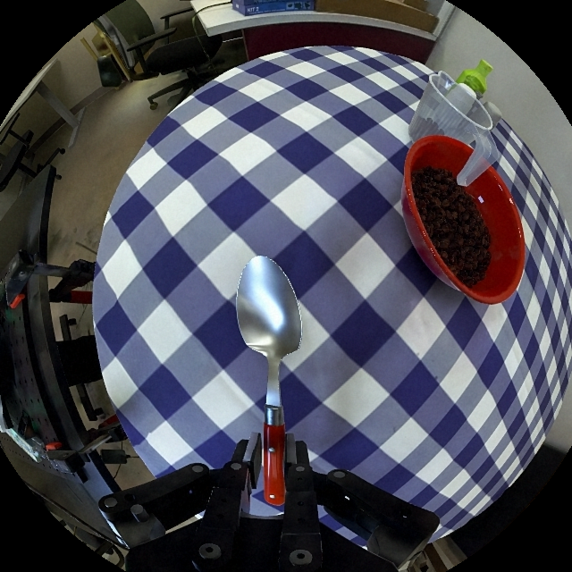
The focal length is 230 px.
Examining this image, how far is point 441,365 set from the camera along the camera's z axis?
17.7 cm

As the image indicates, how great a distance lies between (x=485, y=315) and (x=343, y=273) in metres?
0.18

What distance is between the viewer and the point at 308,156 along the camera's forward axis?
198 mm

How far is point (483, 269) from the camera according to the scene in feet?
0.54

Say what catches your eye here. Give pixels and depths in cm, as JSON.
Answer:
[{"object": "red bowl", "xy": [440, 155], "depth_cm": 16.4}, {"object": "spoon", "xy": [273, 318], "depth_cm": 13.9}, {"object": "clear container", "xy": [463, 117], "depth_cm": 11.9}, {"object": "desk chair", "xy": [167, 63], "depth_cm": 61.7}]

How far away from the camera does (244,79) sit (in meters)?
0.21

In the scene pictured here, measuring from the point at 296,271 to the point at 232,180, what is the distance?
10.7cm

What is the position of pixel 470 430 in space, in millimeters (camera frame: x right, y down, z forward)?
(224, 175, 168)

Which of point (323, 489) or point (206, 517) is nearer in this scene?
point (206, 517)

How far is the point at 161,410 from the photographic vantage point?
0.555 feet

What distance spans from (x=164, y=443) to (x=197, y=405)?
68mm

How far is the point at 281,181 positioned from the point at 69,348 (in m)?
0.39

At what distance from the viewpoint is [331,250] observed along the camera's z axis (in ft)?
0.62

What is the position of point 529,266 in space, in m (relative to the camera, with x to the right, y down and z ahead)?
(0.360, -0.028, 0.192)

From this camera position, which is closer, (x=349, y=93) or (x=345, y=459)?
(x=345, y=459)

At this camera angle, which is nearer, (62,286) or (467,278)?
(467,278)

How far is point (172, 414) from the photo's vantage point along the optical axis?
0.17 metres

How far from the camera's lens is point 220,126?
203mm
